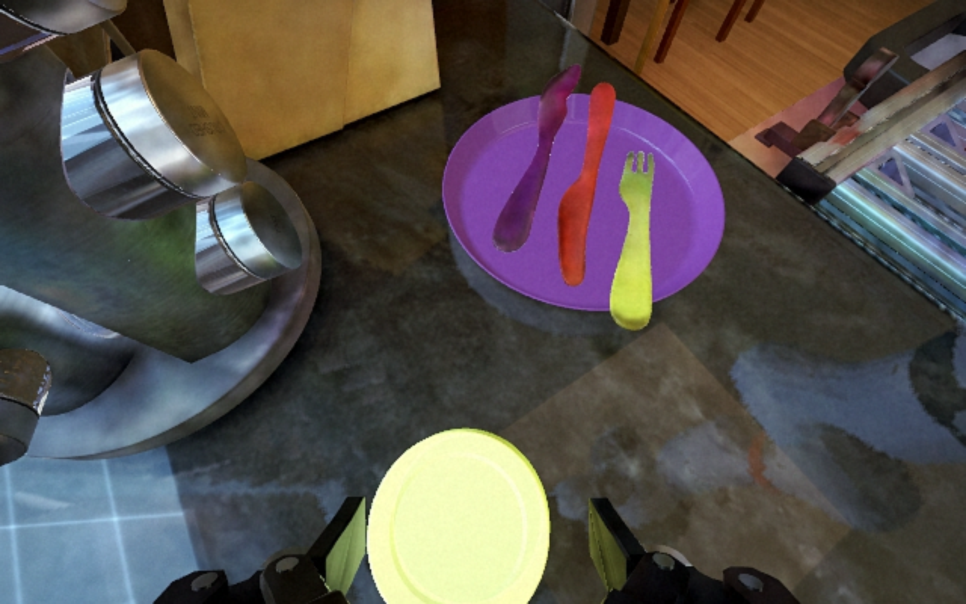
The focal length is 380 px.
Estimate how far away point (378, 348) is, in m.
0.229
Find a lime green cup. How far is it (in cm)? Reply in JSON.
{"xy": [441, 489], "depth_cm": 12.1}
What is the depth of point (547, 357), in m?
0.227
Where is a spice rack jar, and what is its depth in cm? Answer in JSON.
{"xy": [115, 141], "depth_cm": 11.1}
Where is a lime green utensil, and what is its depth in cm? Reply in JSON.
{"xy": [636, 195], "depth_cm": 26.4}
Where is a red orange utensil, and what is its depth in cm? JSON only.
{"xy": [569, 215], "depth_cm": 25.9}
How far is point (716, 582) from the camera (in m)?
0.103
